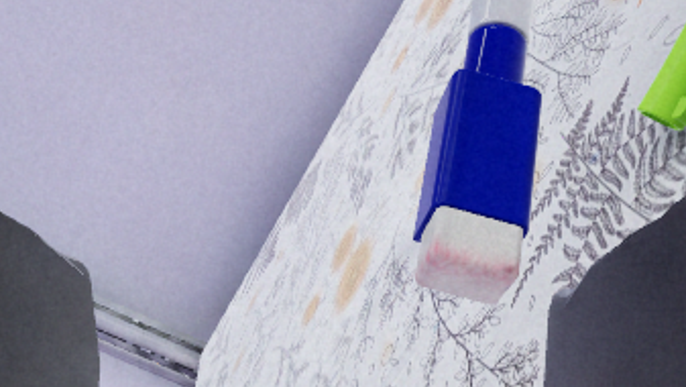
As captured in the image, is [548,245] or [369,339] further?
[369,339]

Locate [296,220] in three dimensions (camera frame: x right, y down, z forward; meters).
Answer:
(-0.033, 0.019, 0.657)

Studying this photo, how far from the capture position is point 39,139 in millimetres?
723

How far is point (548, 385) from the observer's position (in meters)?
0.076

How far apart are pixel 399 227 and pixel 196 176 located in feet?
1.122

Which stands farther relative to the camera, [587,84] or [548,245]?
[587,84]

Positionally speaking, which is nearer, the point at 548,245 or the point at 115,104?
the point at 548,245

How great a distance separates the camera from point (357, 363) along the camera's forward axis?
0.401m

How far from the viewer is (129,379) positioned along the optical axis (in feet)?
2.470

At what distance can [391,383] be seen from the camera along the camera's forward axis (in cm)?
35.4

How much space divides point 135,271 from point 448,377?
1.663 ft

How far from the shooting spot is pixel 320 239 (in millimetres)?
564

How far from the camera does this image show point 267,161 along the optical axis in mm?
737

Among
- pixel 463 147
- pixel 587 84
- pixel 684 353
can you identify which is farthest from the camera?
pixel 587 84

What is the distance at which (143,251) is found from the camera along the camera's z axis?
766mm

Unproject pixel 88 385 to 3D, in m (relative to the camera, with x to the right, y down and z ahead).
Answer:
(-0.021, 0.015, 0.076)

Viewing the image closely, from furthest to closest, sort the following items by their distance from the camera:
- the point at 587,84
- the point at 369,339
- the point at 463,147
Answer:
the point at 369,339, the point at 587,84, the point at 463,147

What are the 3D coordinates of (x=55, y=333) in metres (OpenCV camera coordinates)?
(-0.021, 0.010, 0.067)

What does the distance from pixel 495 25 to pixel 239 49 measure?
57.9 centimetres

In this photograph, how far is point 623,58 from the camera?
0.294 metres

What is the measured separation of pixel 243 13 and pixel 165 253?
21.3cm

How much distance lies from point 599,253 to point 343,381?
179 mm

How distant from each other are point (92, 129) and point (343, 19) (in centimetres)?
21.3
